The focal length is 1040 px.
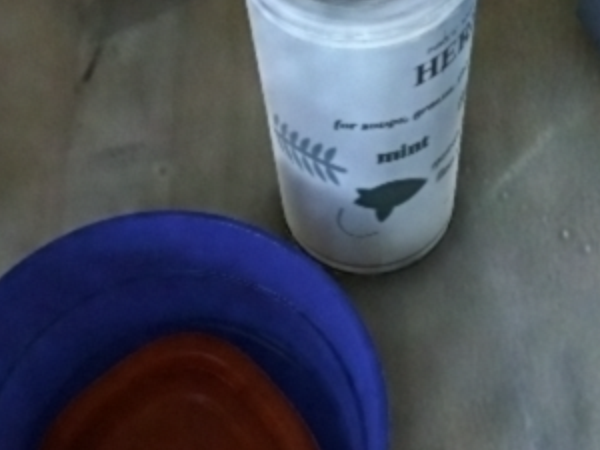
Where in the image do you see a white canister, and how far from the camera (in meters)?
(325, 1), 0.207 meters

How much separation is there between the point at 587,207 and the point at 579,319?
1.38 inches

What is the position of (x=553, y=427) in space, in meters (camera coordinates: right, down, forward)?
(0.066, 0.053, 0.272)

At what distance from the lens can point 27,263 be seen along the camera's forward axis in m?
0.247

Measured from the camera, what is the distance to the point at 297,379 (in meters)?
0.278

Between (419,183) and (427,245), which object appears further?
(427,245)

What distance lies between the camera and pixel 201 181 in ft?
1.032

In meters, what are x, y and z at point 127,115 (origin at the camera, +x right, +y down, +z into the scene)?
(-0.055, -0.035, 0.328)

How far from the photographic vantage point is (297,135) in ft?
0.792

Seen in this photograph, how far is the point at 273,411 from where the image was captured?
10.41 inches

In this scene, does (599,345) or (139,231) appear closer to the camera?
(139,231)

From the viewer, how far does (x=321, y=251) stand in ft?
0.953

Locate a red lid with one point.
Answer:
[181, 421]

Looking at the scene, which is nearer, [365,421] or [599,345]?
[365,421]

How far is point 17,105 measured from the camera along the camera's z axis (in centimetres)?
33.3

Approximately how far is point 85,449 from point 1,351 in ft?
0.116

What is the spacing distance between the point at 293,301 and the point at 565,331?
0.254 ft

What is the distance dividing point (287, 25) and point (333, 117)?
29 millimetres

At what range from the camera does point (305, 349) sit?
0.898 feet
